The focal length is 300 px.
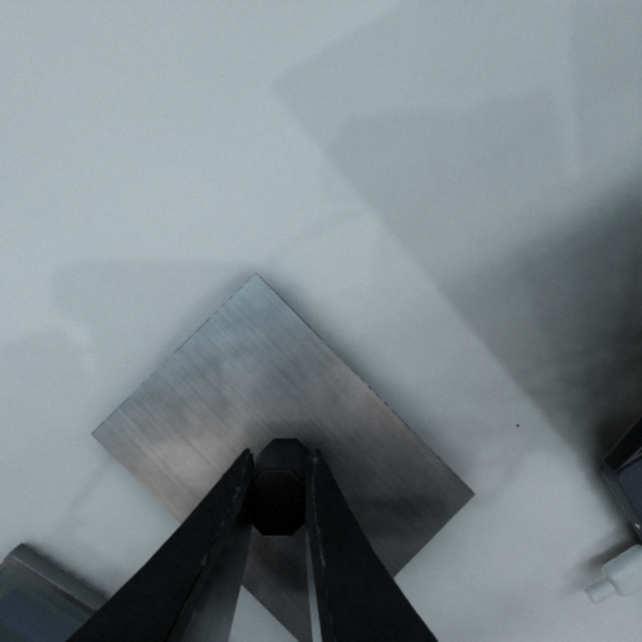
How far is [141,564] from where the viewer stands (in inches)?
4.92

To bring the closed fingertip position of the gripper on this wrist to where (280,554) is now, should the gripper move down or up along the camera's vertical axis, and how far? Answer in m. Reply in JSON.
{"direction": "down", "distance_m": 0.037}

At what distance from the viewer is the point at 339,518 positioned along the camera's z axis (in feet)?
0.240

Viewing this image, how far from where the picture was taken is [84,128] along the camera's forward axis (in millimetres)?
121

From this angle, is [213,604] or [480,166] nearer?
[213,604]

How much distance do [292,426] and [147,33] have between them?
0.166 meters

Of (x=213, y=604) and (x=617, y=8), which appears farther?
(x=617, y=8)

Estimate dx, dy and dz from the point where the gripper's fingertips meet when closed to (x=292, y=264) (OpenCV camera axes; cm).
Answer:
(0.1, -7.2, 2.1)

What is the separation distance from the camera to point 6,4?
119 mm

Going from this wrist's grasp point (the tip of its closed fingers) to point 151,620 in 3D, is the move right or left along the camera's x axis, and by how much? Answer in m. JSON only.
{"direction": "left", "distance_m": 0.016}

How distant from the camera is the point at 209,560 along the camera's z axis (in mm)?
63

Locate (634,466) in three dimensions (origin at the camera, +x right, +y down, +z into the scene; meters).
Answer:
(0.120, 0.056, 0.115)

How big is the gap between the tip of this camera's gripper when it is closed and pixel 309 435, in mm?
13

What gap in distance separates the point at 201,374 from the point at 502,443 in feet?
0.417

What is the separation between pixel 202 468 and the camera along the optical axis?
0.359ft

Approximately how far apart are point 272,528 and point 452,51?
0.188m

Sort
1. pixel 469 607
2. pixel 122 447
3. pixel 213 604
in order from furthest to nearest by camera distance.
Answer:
pixel 469 607
pixel 122 447
pixel 213 604

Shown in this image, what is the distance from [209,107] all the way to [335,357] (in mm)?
113

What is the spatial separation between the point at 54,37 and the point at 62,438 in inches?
6.35

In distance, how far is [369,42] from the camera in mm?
123

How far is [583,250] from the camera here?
0.418 feet

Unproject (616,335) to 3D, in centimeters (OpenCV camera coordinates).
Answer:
(12.7, 0.6, 12.9)

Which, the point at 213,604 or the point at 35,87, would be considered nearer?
the point at 213,604

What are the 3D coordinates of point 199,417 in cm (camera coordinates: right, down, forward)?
(-4.5, 3.5, 10.9)

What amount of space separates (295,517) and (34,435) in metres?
0.116

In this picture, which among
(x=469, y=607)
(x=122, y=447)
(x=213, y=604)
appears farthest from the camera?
(x=469, y=607)

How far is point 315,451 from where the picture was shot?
100mm
